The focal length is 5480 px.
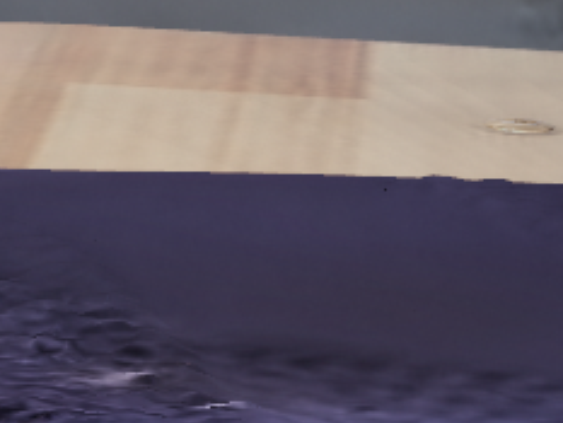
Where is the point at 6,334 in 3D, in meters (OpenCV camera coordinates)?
(-0.019, 0.009, 0.379)

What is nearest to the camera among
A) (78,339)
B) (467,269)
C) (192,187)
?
(78,339)

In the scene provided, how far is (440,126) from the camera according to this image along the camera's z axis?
21.25 inches

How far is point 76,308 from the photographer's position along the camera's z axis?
15.18 inches

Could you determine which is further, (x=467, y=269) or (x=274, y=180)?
(x=274, y=180)

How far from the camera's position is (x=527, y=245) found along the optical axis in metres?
0.418

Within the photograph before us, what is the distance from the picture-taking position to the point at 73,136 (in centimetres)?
52.3

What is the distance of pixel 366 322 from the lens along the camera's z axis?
1.272 feet

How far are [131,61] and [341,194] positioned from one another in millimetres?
137

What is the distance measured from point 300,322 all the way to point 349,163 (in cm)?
13.0

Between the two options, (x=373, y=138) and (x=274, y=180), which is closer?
(x=274, y=180)

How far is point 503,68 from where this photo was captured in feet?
1.900

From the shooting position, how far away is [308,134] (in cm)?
53.1

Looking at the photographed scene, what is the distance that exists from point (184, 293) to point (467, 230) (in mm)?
36

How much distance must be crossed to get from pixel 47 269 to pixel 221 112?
14.7cm

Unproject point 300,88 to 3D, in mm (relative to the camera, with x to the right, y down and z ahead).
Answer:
(2, -13, 559)

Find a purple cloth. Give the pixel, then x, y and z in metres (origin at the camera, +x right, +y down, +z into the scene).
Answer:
(51,313), at (-0.016, 0.007, 0.384)

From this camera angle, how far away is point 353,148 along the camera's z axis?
524 millimetres
